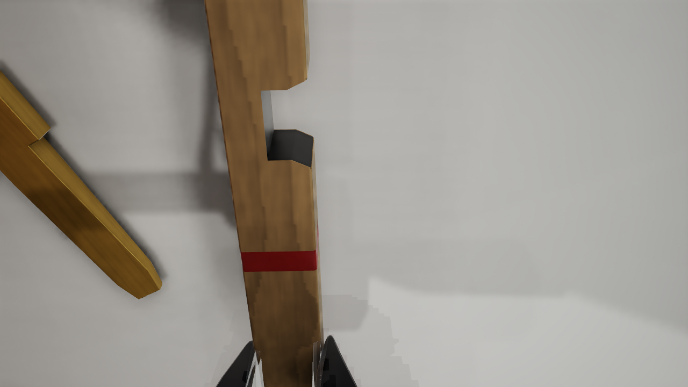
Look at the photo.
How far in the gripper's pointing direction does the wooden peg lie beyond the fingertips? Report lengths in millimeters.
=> 34
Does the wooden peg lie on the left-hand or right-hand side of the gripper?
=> left
